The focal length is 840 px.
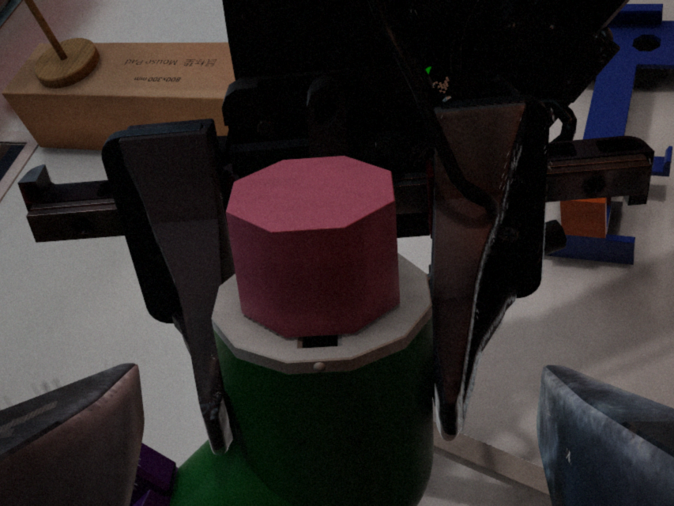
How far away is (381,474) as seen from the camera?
161 mm

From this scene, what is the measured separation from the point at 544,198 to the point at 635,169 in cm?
2.7

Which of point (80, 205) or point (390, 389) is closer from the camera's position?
point (390, 389)

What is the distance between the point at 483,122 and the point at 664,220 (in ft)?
1.247

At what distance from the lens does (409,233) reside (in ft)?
0.785

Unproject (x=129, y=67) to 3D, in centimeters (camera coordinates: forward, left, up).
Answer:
(67.7, 16.7, 15.0)

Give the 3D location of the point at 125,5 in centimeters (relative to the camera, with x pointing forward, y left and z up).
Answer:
(87.2, 22.1, 25.8)

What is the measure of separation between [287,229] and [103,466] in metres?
0.063

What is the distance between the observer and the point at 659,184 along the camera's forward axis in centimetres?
55.5

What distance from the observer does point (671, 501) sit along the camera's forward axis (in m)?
0.066

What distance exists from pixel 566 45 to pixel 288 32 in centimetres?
14.6

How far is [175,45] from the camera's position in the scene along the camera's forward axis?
68.1 cm

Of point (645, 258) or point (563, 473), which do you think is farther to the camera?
point (645, 258)

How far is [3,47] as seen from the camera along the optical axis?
878mm

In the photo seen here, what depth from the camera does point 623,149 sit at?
0.234 metres

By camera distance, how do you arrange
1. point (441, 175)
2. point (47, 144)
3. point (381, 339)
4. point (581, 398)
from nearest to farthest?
point (581, 398) < point (381, 339) < point (441, 175) < point (47, 144)

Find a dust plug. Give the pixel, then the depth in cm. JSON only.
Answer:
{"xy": [324, 232], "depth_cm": 14.0}

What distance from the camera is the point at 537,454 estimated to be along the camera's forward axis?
45.9cm
